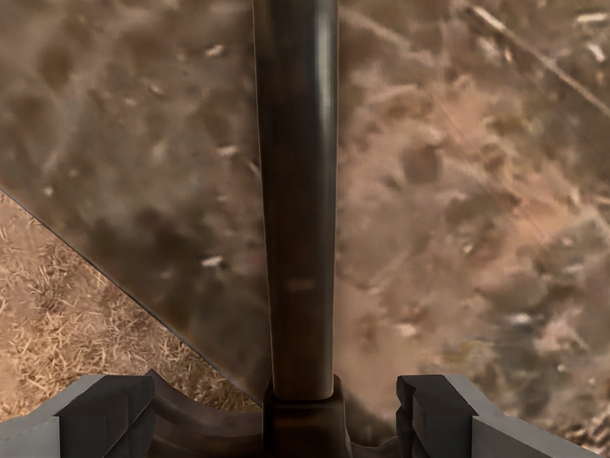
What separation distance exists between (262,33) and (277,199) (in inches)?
2.34

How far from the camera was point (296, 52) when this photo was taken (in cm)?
10.5

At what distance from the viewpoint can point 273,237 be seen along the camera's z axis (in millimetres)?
109

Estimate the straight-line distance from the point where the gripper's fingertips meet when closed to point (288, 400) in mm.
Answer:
42

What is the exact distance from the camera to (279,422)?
0.106m

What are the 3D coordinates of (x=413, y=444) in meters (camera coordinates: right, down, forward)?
(0.022, 0.044, 0.061)

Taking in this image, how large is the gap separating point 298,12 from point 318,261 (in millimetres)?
88

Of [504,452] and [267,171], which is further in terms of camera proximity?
[267,171]

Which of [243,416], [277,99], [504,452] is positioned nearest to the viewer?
[504,452]

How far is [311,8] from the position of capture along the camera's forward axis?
0.105 metres

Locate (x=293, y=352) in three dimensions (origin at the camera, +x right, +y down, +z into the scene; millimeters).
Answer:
(-4, 45, 109)

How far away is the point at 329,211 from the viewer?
10.8cm

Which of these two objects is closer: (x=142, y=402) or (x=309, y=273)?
(x=142, y=402)

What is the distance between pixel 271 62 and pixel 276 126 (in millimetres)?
23

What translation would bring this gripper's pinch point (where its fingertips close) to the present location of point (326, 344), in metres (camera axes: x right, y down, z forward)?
(0.015, 0.001, 0.037)

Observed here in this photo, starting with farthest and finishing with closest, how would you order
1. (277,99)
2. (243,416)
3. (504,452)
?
1. (243,416)
2. (277,99)
3. (504,452)

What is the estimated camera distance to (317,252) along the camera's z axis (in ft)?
0.353

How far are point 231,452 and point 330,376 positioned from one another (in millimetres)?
45

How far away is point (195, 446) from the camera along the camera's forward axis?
10.9cm

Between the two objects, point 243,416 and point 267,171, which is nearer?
point 267,171

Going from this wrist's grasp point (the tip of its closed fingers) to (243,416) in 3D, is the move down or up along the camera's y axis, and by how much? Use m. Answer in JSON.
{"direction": "down", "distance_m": 0.039}

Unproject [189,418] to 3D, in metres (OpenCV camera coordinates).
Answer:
(-0.048, 0.078, 0.123)

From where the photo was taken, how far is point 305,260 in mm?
108

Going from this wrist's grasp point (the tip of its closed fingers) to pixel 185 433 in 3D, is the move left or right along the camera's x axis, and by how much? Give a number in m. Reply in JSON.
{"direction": "left", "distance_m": 0.038}

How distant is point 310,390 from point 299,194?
2.82 inches

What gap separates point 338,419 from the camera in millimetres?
107

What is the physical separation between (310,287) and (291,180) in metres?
0.039
